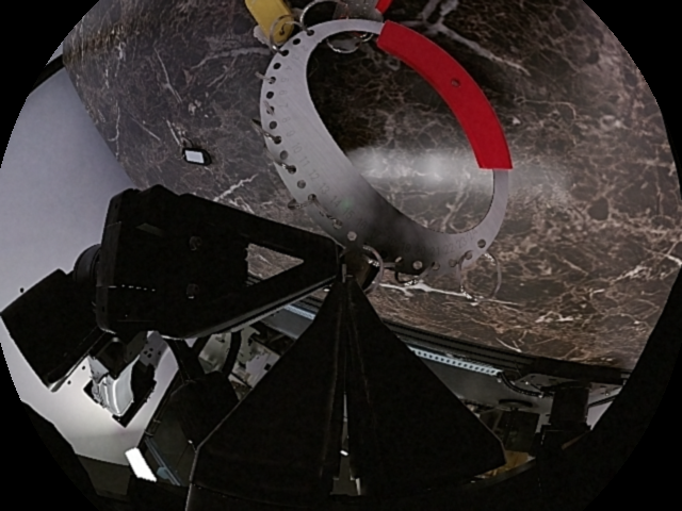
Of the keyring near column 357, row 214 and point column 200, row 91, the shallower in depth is the keyring near column 357, row 214.
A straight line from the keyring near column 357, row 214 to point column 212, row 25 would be 17 centimetres long.
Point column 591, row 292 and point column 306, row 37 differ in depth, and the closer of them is point column 306, row 37.
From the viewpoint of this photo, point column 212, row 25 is 10 centimetres away.
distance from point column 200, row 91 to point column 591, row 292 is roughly 37 centimetres
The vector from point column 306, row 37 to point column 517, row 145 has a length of 12 centimetres.
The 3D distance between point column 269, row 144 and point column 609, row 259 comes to 23 centimetres.
